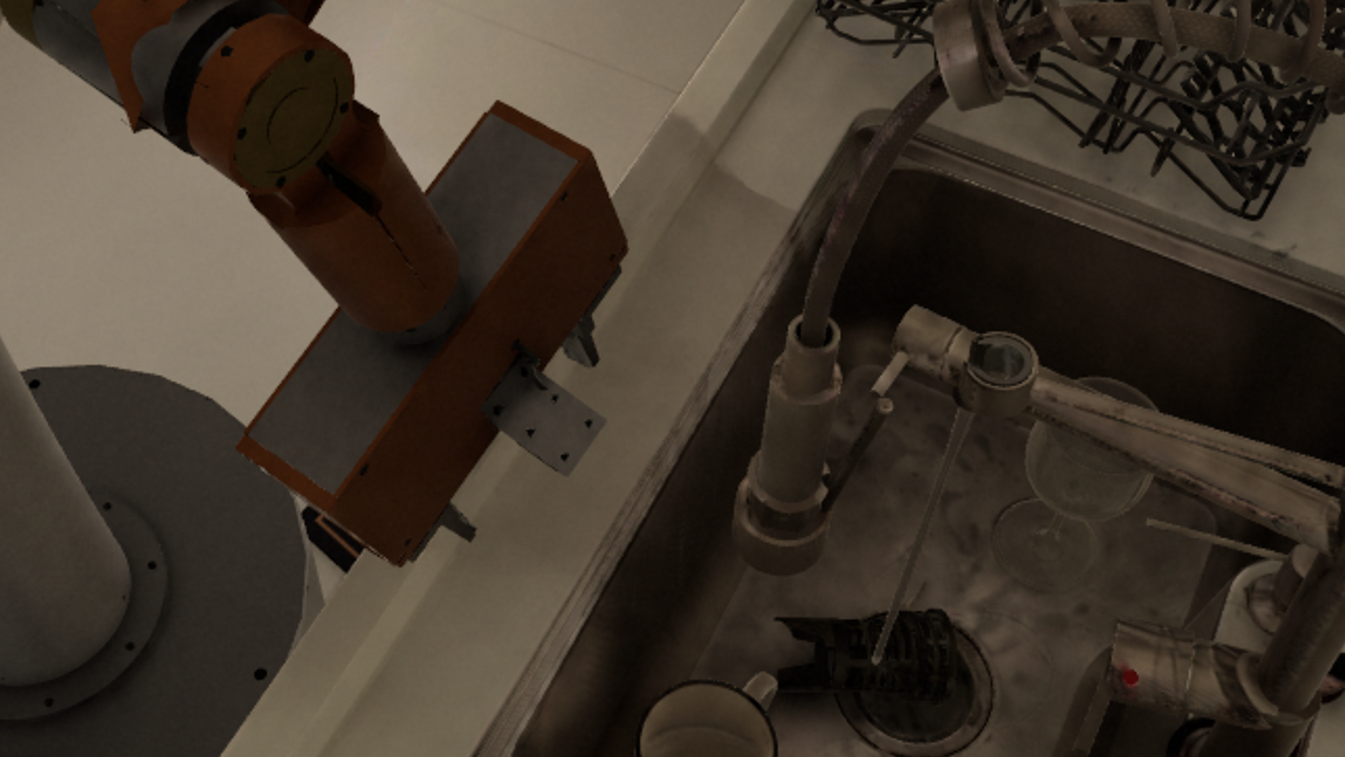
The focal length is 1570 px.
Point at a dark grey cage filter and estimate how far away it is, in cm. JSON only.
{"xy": [908, 651], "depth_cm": 116.4}
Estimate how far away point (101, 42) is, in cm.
41.6
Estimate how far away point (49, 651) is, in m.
1.440
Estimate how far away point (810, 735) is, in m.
1.121
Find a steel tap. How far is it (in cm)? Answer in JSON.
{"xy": [1150, 674], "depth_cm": 82.9}
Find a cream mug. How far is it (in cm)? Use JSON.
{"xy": [685, 739], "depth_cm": 104.4}
